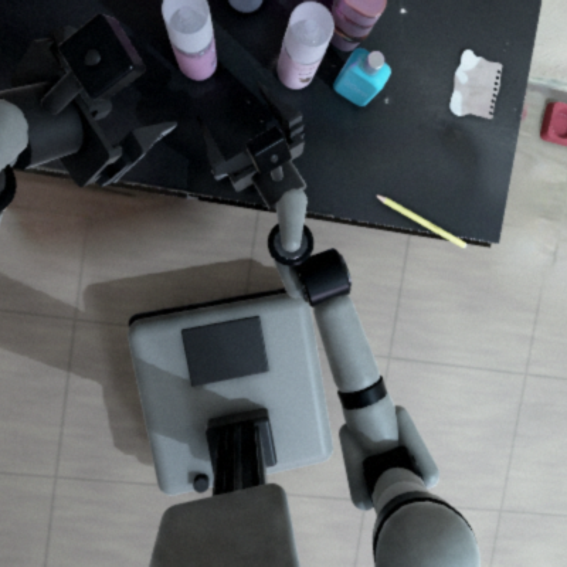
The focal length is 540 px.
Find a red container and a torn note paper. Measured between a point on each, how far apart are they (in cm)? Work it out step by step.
Red container: at (556, 124), depth ~ 168.3 cm
Torn note paper: at (469, 90), depth ~ 80.5 cm
Gap across the image ~ 54.7 cm
Depth gap = 168.3 - 80.5 = 87.8 cm
Distance = sqrt(gap across the image**2 + depth gap**2) = sqrt(54.7**2 + 87.8**2) = 103.4 cm
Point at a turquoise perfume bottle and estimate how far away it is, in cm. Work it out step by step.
Position in the image: (349, 81)
Edge pixels: (344, 66), (381, 90)
Size in pixels = sqrt((381 - 344)**2 + (90 - 66)**2) = 44 px
True size ~ 5.4 cm
Depth = focal length * true size / size in pixels = 540 * 5.4 / 44 = 66.3 cm
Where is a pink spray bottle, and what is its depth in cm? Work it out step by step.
Position in the image: (199, 68)
Edge pixels: (177, 62), (215, 53)
Size in pixels = sqrt((215 - 177)**2 + (62 - 53)**2) = 39 px
True size ~ 5.0 cm
Depth = focal length * true size / size in pixels = 540 * 5.0 / 39 = 69.2 cm
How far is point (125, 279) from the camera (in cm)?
153.6
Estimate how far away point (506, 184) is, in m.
0.831
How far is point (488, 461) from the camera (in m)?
1.762
